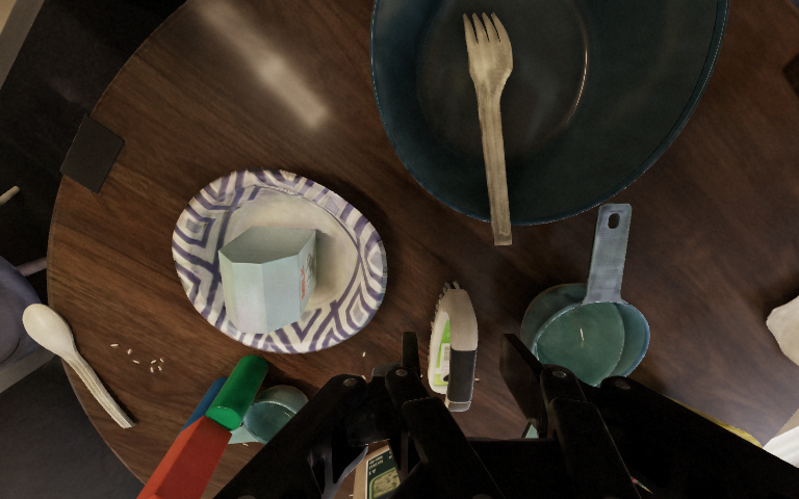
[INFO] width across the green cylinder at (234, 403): 2.8 cm
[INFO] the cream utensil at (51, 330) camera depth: 28.1 cm
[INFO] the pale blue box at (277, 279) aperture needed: 7.3 cm
